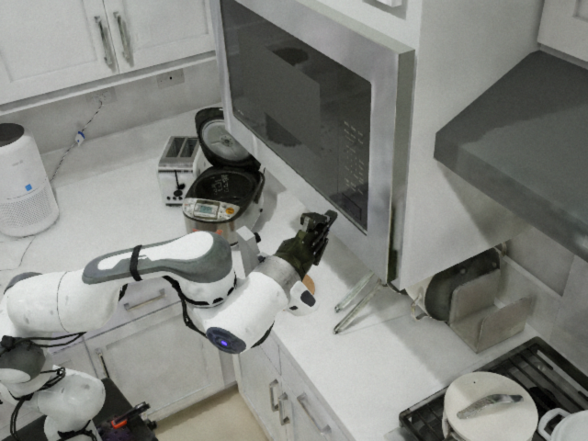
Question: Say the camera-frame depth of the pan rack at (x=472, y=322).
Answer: Roughly 183 centimetres.

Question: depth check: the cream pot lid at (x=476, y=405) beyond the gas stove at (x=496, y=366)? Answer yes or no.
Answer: No.

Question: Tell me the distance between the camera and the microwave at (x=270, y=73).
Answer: Roughly 138 centimetres.

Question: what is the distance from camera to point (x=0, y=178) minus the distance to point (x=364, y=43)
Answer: Roughly 108 centimetres.

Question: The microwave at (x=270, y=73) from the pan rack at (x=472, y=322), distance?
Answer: Roughly 96 centimetres.

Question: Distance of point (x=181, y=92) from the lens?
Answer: Roughly 259 centimetres.

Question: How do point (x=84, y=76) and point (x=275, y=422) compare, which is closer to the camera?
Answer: Point (x=84, y=76).

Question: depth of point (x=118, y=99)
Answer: Roughly 247 centimetres.

